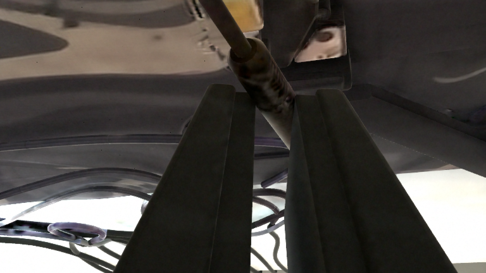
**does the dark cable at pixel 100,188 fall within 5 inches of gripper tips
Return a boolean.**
False

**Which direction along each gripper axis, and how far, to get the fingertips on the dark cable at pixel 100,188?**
3.6 inches to the left; 4.2 inches down; 6.3 inches forward

